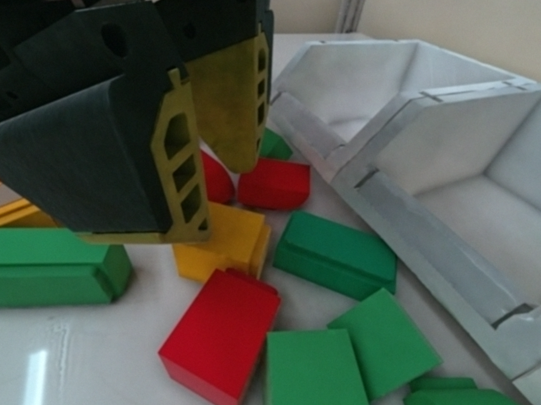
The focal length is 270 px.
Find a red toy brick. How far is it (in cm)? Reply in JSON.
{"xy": [197, 345], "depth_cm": 9.7}
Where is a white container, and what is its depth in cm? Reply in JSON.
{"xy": [489, 199], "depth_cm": 22.5}
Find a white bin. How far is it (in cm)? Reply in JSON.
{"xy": [329, 107], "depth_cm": 28.3}
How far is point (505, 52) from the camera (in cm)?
44.9
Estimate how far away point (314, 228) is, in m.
0.155
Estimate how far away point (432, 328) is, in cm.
14.3
